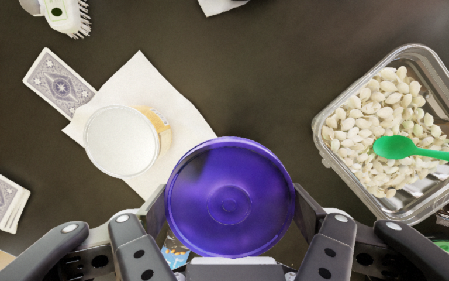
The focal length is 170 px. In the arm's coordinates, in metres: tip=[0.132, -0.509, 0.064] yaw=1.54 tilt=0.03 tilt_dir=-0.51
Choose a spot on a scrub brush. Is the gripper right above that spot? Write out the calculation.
Scrub brush: pixel (64, 12)
Where the gripper would land: (228, 152)
Offset right in the image ≈ -0.192 m
Offset up in the image ≈ 0.167 m
Image right, in the arm's axes = (cos(yaw), sin(yaw)) = (cos(1.54), sin(1.54)) = (0.031, 1.000)
Image up, in the arm's axes = (-sin(yaw), cos(yaw)) = (-1.000, 0.031)
Move = offset right × image right + offset up × image up = -0.192 × (0.031, 1.000) + 0.167 × (-1.000, 0.031) = (-0.173, -0.187) m
Target = tip + move = (0.132, -0.509) + (-0.173, -0.187) = (-0.041, -0.696) m
Distance to move = √((-0.173)² + (-0.187)²) = 0.255 m
Lined up (within 0.02 m)? 0.255 ≥ 0.02, so no
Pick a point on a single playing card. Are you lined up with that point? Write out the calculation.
Single playing card: pixel (75, 89)
Where the gripper would land: (228, 152)
Offset right in the image ≈ -0.218 m
Offset up in the image ≈ 0.083 m
Image right, in the arm's axes = (cos(yaw), sin(yaw)) = (cos(1.54), sin(1.54)) = (0.031, 1.000)
Image up, in the arm's axes = (-sin(yaw), cos(yaw)) = (-1.000, 0.031)
Move = offset right × image right + offset up × image up = -0.218 × (0.031, 1.000) + 0.083 × (-1.000, 0.031) = (-0.090, -0.215) m
Target = tip + move = (0.132, -0.509) + (-0.090, -0.215) = (0.042, -0.724) m
Distance to move = √((-0.090)² + (-0.215)²) = 0.233 m
Lined up (within 0.02 m)? 0.233 ≥ 0.02, so no
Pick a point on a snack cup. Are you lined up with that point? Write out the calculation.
Snack cup: pixel (134, 153)
Where the gripper would land: (228, 152)
Offset right in the image ≈ -0.109 m
Offset up in the image ≈ 0.008 m
Image right, in the arm's axes = (cos(yaw), sin(yaw)) = (cos(1.54), sin(1.54)) = (0.031, 1.000)
Image up, in the arm's axes = (-sin(yaw), cos(yaw)) = (-1.000, 0.031)
Move = offset right × image right + offset up × image up = -0.109 × (0.031, 1.000) + 0.008 × (-1.000, 0.031) = (-0.011, -0.109) m
Target = tip + move = (0.132, -0.509) + (-0.011, -0.109) = (0.121, -0.618) m
Distance to move = √((-0.011)² + (-0.109)²) = 0.110 m
Lined up (within 0.02 m)? 0.110 ≥ 0.02, so no
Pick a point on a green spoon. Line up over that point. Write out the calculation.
Green spoon: pixel (397, 151)
Where the gripper would land: (228, 152)
Offset right in the image ≈ 0.210 m
Offset up in the image ≈ 0.006 m
Image right, in the arm's axes = (cos(yaw), sin(yaw)) = (cos(1.54), sin(1.54)) = (0.031, 1.000)
Image up, in the arm's axes = (-sin(yaw), cos(yaw)) = (-1.000, 0.031)
Move = offset right × image right + offset up × image up = 0.210 × (0.031, 1.000) + 0.006 × (-1.000, 0.031) = (0.001, 0.210) m
Target = tip + move = (0.132, -0.509) + (0.001, 0.210) = (0.133, -0.299) m
Distance to move = √(0.001² + 0.210²) = 0.210 m
Lined up to begin with (within 0.02 m)? 0.210 ≥ 0.02, so no
